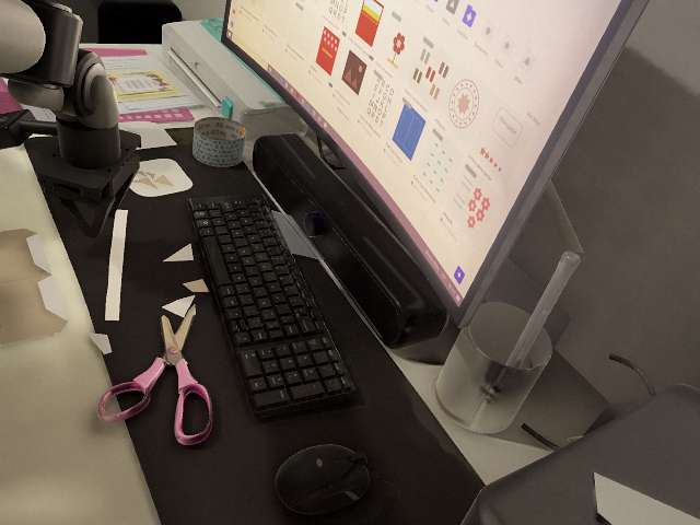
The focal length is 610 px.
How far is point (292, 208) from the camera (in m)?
0.839
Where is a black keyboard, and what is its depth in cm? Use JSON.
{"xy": [284, 369], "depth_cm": 60.8}
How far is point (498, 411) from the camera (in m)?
0.599
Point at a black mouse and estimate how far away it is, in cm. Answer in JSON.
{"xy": [324, 471], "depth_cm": 50.7}
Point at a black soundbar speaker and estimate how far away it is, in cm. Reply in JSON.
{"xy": [353, 242], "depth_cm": 72.4}
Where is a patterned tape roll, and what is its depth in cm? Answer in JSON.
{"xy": [229, 146], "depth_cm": 89.4}
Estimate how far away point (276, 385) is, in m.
0.590
